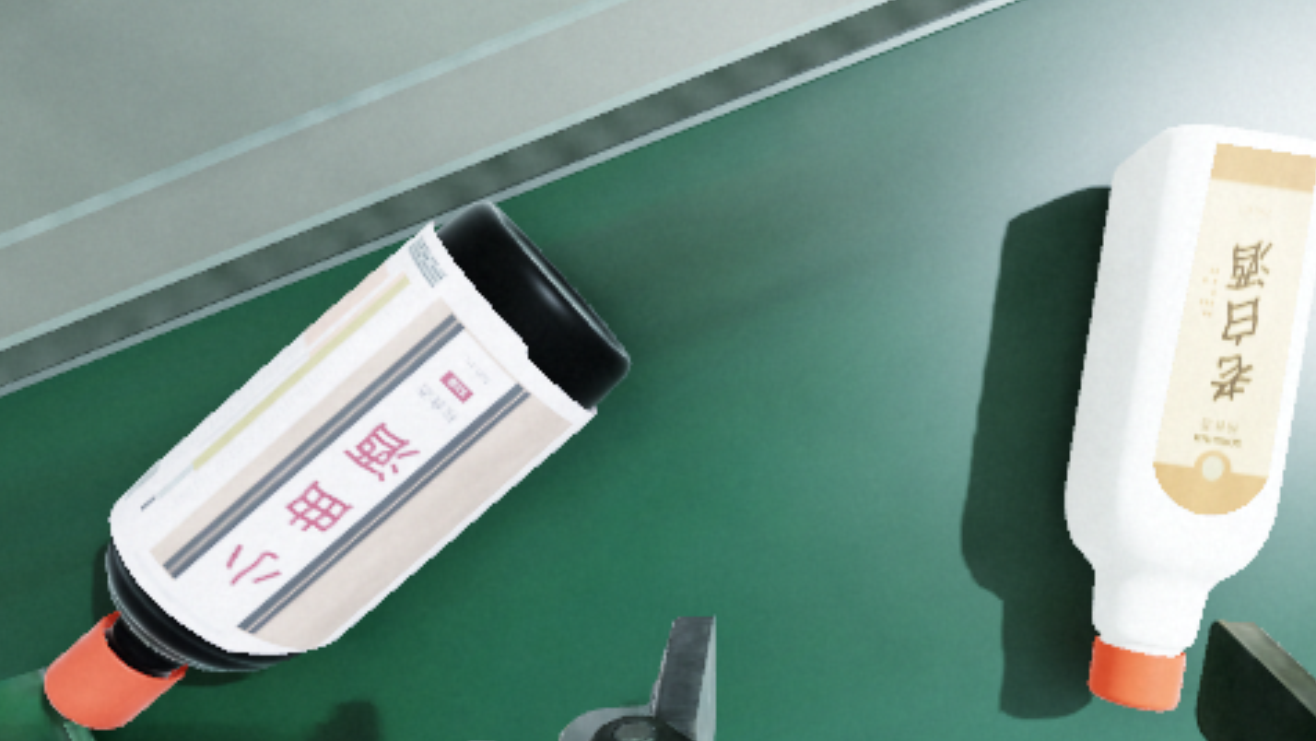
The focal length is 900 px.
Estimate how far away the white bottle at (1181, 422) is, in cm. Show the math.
Real size ≈ 16.1 cm
Endpoints: (1143, 652), (1230, 127)
Size in pixels = √((1230 - 1143)² + (652 - 127)²) = 532 px
Distance from the camera = focal length · real size / size in pixels = 900 · 16.1 / 532 = 27.2 cm
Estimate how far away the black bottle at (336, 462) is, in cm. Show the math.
Real size ≈ 7.2 cm
Endpoints: (260, 373), (424, 563)
Size in pixels = √((424 - 260)² + (563 - 373)²) = 251 px
Distance from the camera = focal length · real size / size in pixels = 900 · 7.2 / 251 = 25.8 cm
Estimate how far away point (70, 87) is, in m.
0.307
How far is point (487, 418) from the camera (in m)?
0.259
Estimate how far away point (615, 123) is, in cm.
30.5
